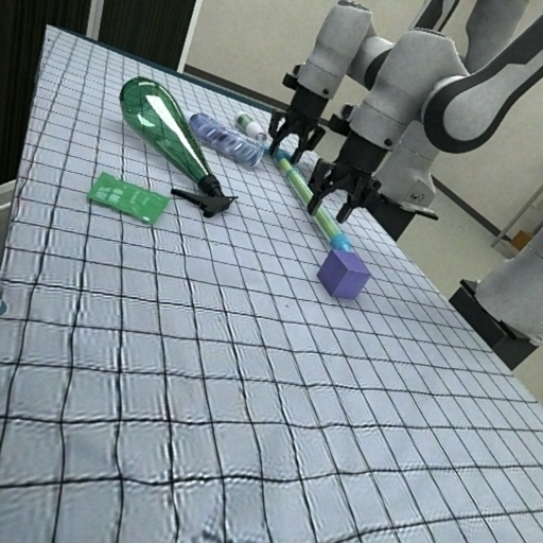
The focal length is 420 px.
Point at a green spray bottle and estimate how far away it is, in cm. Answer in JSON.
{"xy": [140, 92], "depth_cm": 71.9}
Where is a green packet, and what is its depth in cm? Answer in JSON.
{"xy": [115, 195], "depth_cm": 56.5}
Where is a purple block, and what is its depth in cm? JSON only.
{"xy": [343, 277], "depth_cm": 60.0}
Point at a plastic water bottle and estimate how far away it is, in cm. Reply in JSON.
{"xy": [232, 142], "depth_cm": 87.2}
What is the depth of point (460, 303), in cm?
88.9
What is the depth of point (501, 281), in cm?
83.2
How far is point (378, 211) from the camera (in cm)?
117.7
